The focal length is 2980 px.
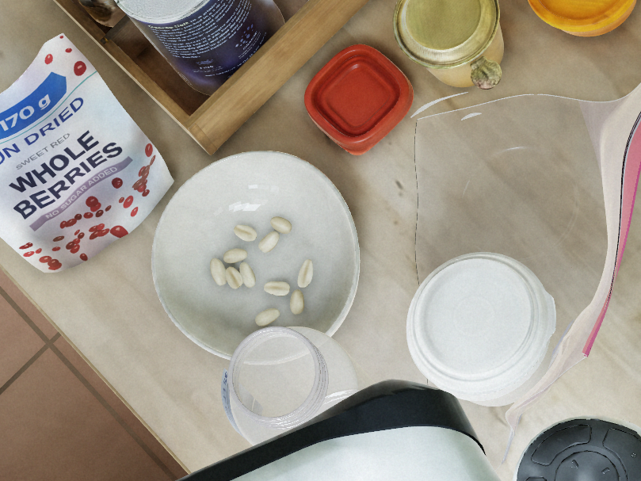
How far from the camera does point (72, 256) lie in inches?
82.23

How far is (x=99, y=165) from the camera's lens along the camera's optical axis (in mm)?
2035

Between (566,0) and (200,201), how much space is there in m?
0.286

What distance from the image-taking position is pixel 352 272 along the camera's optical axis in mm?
2010

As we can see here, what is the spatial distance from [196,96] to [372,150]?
5.38 inches

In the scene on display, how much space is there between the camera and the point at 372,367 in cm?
201.6

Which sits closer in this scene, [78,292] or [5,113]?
[5,113]

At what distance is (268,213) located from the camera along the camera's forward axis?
2.058 meters

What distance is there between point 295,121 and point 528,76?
16.9 cm

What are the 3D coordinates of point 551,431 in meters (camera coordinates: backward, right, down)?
(-1.469, 0.114, 0.094)

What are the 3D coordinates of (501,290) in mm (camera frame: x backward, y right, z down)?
(-1913, 117, 32)

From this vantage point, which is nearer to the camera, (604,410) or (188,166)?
(604,410)

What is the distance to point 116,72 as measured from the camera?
2140 mm

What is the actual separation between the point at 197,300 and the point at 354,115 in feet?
0.558

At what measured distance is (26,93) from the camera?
1.963 metres

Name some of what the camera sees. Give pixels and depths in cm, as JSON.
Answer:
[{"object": "gold container", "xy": [465, 19], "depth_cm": 199.9}, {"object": "salt canister", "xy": [248, 14], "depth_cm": 202.4}, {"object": "printed food bag", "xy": [48, 186], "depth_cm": 202.2}, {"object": "small red container", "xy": [343, 95], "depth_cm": 207.8}]

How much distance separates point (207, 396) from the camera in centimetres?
204.2

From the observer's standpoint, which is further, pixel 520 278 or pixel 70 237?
pixel 70 237
